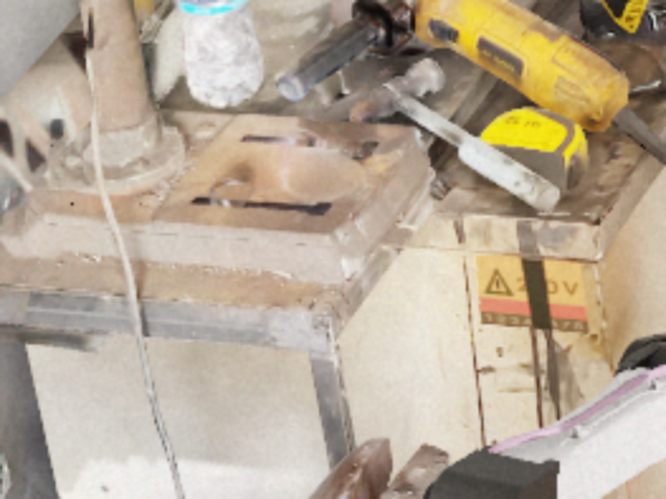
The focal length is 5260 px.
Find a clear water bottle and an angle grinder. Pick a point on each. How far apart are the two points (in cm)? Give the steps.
Clear water bottle: at (213, 36), depth ≈ 443.2 cm
Angle grinder: at (553, 69), depth ≈ 440.2 cm
Offset in the image plane ≈ 28.8 cm
Depth offset = 443.2 − 440.2 = 3.0 cm
Straight-line distance = √(offset in the image plane² + depth offset²) = √(28.8² + 3.0²) = 29.0 cm
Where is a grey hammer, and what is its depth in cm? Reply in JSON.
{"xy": [416, 84], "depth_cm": 442.3}
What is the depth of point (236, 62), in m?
4.45
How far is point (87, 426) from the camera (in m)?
4.58
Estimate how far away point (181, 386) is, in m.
4.52
